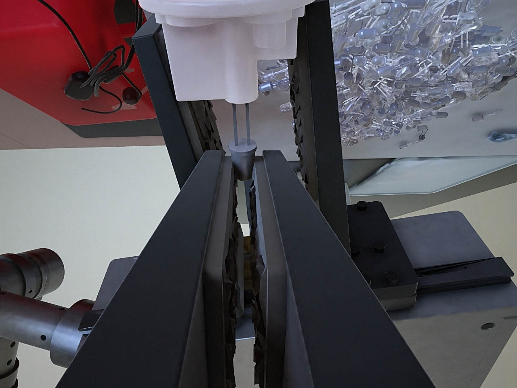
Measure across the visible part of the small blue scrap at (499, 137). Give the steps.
Physical span ≈ 2.6 cm
Edges: (489, 136), (514, 139)
Apparent span = sqrt((514 - 489)^2 + (139 - 136)^2) = 25 px
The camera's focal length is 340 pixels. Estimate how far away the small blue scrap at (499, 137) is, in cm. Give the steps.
Depth = focal length * physical span / apparent span = 340 * 2.6 / 25 = 35.4 cm
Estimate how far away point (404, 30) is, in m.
0.17
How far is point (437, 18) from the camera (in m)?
0.17
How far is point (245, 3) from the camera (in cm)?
4.5
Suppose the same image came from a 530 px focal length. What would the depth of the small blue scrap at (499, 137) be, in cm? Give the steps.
Depth = focal length * physical span / apparent span = 530 * 2.6 / 25 = 55.1 cm
